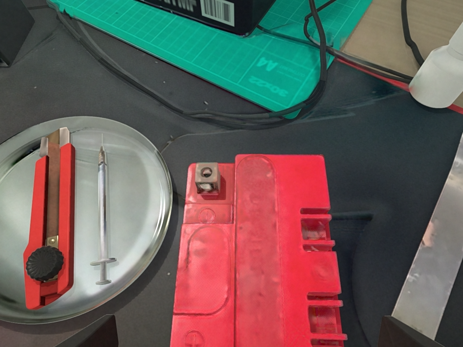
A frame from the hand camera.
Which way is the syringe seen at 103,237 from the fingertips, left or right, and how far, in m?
left: 0.096 m
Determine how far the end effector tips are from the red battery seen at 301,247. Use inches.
1.6 in
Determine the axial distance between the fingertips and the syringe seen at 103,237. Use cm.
10.2 cm
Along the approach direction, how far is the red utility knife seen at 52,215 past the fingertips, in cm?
11.4 cm
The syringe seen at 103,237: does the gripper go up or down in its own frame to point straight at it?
down
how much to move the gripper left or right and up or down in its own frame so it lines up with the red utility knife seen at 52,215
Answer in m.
left: 0.137 m, down: 0.011 m
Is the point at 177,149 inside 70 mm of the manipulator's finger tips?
no
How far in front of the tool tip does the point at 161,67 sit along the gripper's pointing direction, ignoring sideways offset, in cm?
22.1 cm
